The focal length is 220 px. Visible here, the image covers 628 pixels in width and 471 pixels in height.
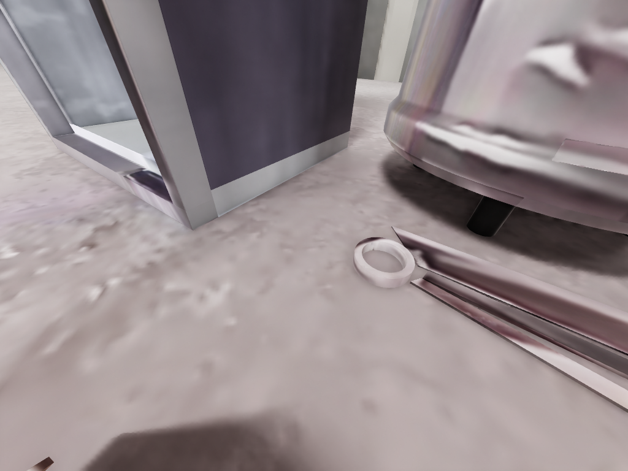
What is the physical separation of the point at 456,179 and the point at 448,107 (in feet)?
0.261

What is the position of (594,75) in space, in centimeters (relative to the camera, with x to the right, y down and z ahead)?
(20.4, -11.6, 15.9)

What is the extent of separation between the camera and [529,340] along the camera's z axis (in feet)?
0.598

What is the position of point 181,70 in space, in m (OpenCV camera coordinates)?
(-0.123, -0.152, 0.203)

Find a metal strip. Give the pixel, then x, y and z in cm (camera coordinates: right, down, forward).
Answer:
(592, 325), at (25.0, 8.1, 19.7)

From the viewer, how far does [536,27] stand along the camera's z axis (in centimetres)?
17.1

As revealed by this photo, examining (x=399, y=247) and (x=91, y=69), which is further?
(x=91, y=69)

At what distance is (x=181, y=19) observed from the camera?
0.620 ft

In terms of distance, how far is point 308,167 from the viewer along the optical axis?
0.444m

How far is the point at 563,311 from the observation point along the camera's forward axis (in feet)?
0.677

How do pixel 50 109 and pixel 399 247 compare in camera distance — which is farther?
pixel 50 109

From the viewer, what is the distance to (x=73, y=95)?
0.435 meters

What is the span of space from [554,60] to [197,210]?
1.186 feet

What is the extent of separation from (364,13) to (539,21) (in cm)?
35.1

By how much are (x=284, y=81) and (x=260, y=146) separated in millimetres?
96

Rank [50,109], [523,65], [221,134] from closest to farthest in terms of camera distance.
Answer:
[523,65] < [221,134] < [50,109]

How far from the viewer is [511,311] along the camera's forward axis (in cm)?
20.1

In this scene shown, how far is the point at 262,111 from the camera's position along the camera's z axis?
296 millimetres
